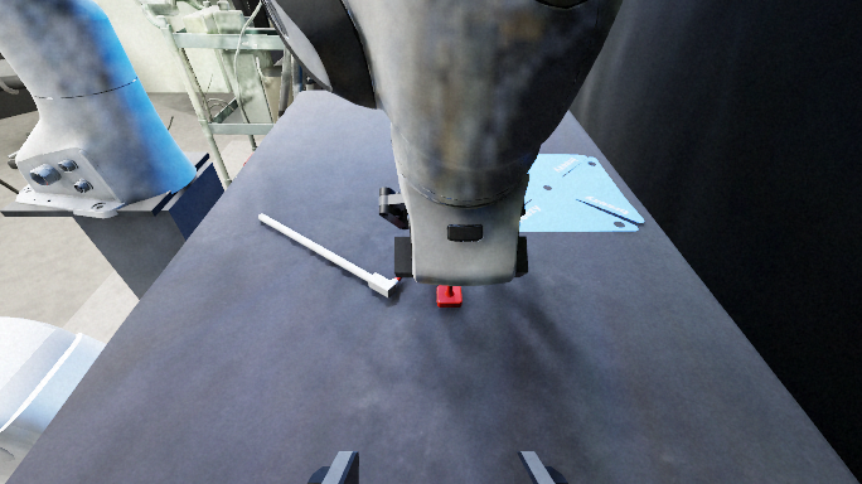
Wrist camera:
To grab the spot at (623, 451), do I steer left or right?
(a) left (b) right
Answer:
b
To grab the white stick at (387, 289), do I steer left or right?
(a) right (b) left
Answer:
b
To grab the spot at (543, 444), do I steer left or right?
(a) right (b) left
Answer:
a
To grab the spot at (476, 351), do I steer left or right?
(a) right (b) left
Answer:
a
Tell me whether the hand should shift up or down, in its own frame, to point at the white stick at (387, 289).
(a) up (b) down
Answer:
a
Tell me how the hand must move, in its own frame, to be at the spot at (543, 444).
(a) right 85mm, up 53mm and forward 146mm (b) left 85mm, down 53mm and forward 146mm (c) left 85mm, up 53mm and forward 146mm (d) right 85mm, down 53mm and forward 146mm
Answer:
d
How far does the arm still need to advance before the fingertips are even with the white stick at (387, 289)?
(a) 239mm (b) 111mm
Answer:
a
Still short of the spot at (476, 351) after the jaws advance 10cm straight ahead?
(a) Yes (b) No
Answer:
a
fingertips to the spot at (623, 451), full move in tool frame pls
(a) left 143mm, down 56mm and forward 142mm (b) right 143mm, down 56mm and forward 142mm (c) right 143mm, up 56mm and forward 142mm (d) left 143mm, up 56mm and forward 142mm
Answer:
b
